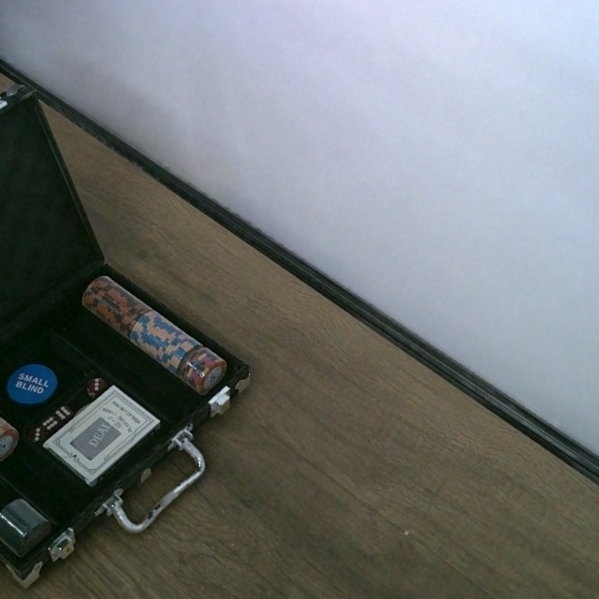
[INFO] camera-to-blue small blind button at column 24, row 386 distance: 113.2 cm
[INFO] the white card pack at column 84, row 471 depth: 105.2 cm
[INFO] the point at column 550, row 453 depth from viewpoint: 112.0 cm
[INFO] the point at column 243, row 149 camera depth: 125.1 cm
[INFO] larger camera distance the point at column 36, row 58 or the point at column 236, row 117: the point at column 36, row 58
